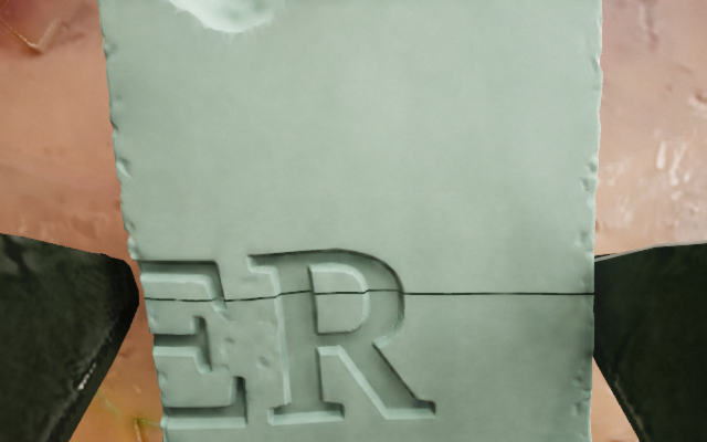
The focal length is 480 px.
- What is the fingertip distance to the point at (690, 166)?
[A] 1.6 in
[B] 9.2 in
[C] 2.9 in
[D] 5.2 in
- [D]
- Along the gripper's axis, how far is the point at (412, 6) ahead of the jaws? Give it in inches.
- 0.3 in.
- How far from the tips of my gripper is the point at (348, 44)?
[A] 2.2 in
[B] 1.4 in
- [B]
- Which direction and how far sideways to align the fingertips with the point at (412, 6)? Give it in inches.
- Right by 0.4 in.
